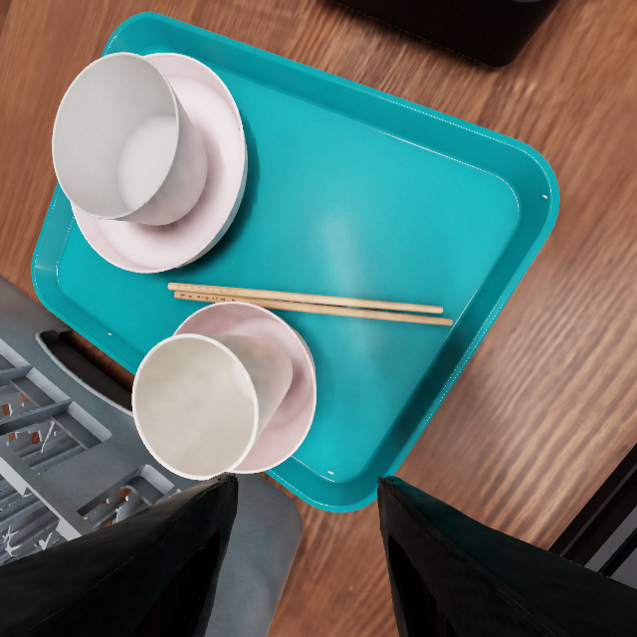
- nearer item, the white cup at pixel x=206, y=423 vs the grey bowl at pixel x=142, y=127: the white cup
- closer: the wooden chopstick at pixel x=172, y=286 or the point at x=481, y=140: the point at x=481, y=140
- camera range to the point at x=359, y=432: 7.5 inches
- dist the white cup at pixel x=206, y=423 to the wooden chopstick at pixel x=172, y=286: 5.2 inches
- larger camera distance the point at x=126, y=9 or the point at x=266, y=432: the point at x=126, y=9
